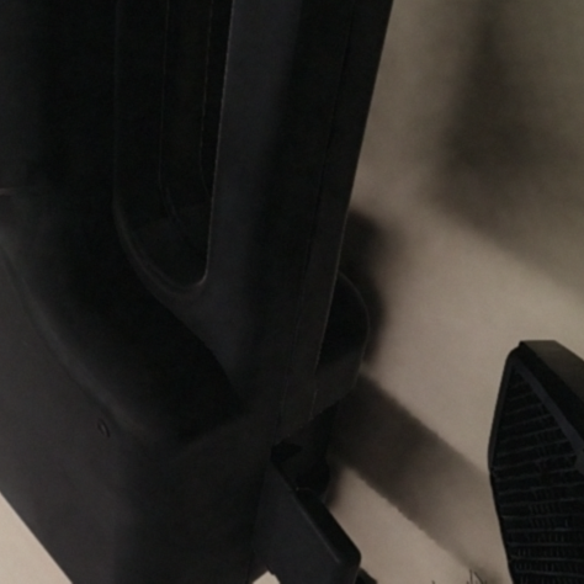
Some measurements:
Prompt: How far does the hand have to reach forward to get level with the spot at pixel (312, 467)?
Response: 6.7cm.

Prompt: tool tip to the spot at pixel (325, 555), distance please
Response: 6.5cm.

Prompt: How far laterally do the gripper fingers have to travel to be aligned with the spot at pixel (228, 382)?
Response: Right 1.4cm.

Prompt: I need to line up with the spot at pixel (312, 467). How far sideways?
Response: Right 3.8cm.

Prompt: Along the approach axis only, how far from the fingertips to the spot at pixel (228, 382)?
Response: 3.4cm.

